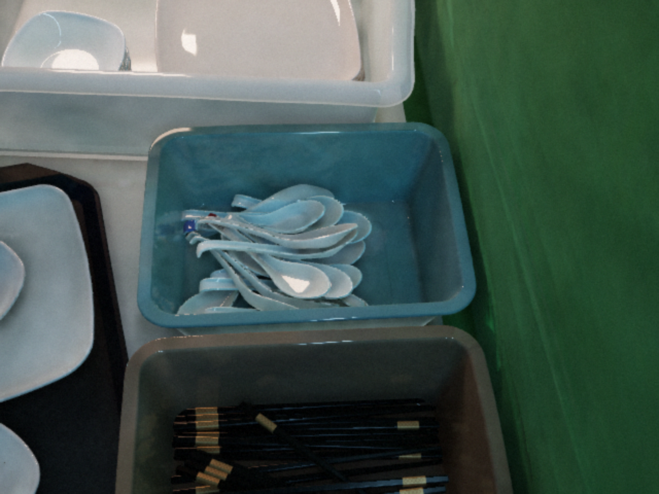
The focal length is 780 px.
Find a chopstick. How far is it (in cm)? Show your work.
Position in the image: (363, 426)
Endpoints: (287, 425), (439, 425)
Apparent span = 439 − 287 = 152 px
Physical span ≈ 13.8 cm
Distance from the camera = focal length × physical span ÷ apparent span = 780 × 13.8 ÷ 152 = 70.8 cm
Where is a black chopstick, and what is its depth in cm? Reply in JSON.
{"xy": [333, 488], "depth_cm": 66.3}
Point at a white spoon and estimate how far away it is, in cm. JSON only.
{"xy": [296, 282], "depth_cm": 75.8}
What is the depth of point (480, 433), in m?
0.640
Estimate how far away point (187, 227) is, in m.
0.796
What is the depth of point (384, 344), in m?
0.675
